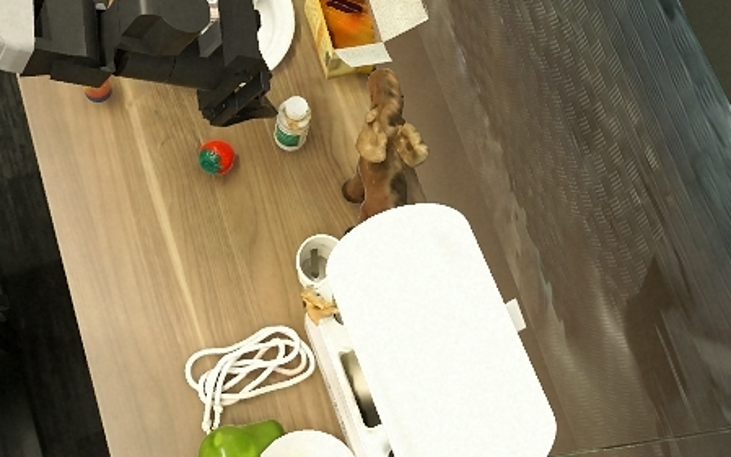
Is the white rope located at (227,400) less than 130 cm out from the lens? yes
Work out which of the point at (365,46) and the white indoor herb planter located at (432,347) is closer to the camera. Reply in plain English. Depth-wise, of the point at (365,46) and the white indoor herb planter located at (432,347), the nearer is the white indoor herb planter located at (432,347).
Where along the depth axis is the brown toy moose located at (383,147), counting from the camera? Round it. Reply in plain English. The brown toy moose located at (383,147) lies at roughly 95 cm from the camera.
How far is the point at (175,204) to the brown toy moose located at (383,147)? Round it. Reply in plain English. The real-world distance between the point at (175,204) and the brown toy moose located at (383,147) is approximately 28 cm.
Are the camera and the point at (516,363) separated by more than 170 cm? no
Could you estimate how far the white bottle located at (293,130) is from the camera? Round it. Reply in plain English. The camera depth at the white bottle located at (293,130) is 103 cm.
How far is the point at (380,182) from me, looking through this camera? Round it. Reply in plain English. Measured from the camera, the point at (380,182) is 98 cm away.
